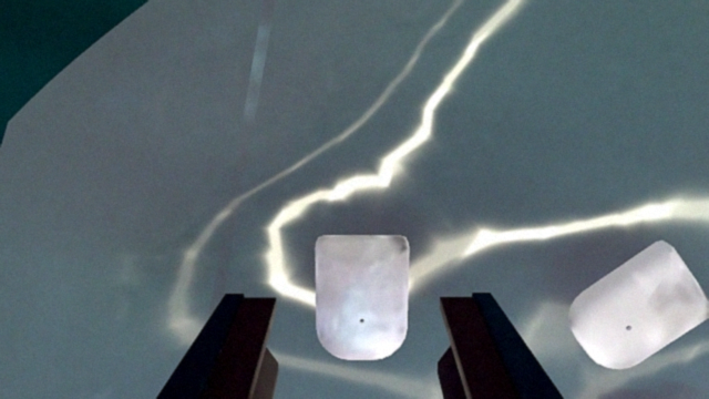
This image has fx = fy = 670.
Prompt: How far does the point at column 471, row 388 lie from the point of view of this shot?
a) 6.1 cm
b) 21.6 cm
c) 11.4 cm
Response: c

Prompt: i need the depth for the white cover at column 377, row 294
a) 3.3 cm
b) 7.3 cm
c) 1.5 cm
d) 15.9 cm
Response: d

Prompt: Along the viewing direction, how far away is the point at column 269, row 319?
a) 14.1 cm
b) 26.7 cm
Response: a

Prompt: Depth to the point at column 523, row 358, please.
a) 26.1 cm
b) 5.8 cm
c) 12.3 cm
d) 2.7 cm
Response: c

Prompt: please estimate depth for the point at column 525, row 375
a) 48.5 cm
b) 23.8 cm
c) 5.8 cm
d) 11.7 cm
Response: d

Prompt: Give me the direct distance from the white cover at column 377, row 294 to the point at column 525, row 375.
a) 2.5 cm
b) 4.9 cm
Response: b

